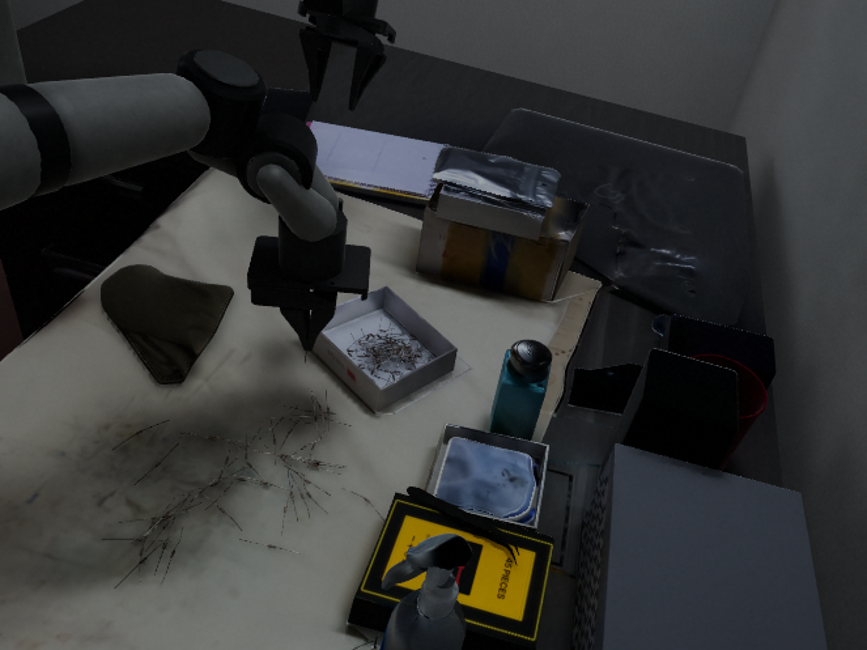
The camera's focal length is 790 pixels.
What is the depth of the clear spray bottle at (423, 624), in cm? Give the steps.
Real span ≈ 5.3 cm
Endpoints: (388, 622), (465, 628)
Span in pixels = √((465 - 388)² + (628 - 622)²) = 77 px
Distance = focal length · real span / span in pixels = 790 · 5.3 / 77 = 54.4 cm
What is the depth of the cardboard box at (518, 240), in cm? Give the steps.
Real span ≈ 19.7 cm
Endpoints: (422, 220), (575, 253)
Span in pixels = √((575 - 422)² + (253 - 220)²) = 157 px
Distance = focal length · real span / span in pixels = 790 · 19.7 / 157 = 99.1 cm
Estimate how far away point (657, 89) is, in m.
2.164
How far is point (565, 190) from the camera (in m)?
1.160
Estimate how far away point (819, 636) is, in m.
0.568
